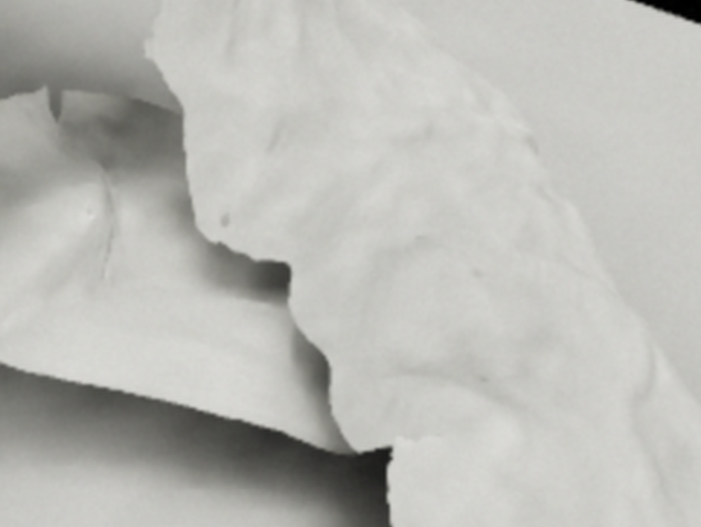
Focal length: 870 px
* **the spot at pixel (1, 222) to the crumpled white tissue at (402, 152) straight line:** 1.6 inches.
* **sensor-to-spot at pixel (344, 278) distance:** 3.3 inches.
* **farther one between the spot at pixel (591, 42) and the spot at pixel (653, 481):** The spot at pixel (591, 42).
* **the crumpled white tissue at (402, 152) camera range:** 3.6 inches.
